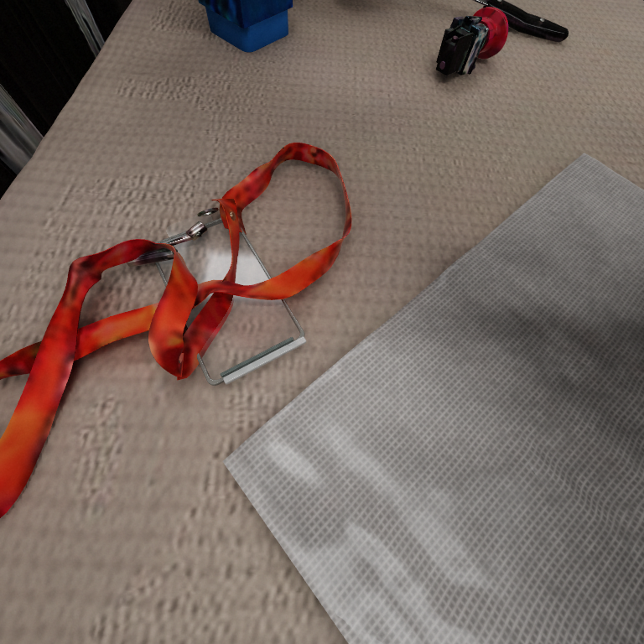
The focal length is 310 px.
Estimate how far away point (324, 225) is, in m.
0.208
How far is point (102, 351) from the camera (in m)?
0.164
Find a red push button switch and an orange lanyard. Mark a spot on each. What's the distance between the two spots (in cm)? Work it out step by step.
Red push button switch: at (491, 33), depth ~ 27.7 cm
Orange lanyard: at (259, 324), depth ~ 17.2 cm
Offset in the image plane ~ 32.5 cm
Depth offset = 27.7 - 17.2 = 10.5 cm
Distance = sqrt(offset in the image plane**2 + depth offset**2) = sqrt(32.5**2 + 10.5**2) = 34.2 cm
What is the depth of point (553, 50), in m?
0.323
